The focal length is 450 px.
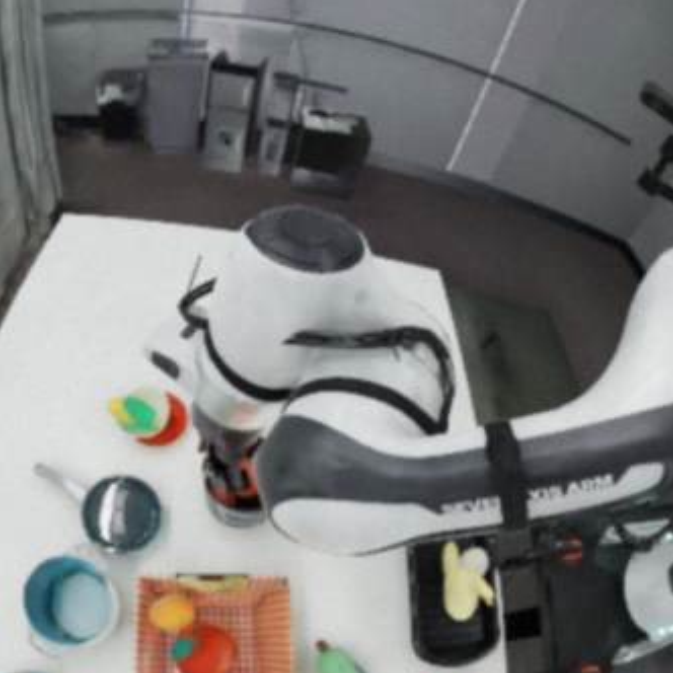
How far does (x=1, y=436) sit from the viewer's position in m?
0.544

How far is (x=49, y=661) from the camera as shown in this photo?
378 millimetres

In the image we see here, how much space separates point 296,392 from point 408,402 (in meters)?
0.066

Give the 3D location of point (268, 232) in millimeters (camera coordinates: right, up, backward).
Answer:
(-37, 59, -248)

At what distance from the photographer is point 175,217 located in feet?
6.990

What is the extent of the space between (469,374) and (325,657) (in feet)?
5.446

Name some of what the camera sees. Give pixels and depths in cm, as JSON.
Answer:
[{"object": "red plush tomato", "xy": [201, 649], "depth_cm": 40.4}, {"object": "teal pot", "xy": [71, 578], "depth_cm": 45.9}]

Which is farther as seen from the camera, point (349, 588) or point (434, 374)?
point (349, 588)

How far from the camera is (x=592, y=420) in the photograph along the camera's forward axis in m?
0.172

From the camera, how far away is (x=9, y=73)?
120.7 cm

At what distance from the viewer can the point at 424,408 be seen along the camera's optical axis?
10.18 inches

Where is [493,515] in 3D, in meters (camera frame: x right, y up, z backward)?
(0.078, -0.084, -0.196)

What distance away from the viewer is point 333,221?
0.269m

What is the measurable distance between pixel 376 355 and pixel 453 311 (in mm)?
2058

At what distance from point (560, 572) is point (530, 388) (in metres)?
1.595

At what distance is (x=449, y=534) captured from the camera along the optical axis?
212 mm

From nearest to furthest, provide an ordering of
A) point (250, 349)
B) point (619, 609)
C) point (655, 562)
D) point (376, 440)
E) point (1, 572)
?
1. point (376, 440)
2. point (250, 349)
3. point (1, 572)
4. point (655, 562)
5. point (619, 609)

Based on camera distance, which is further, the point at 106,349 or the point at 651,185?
the point at 106,349
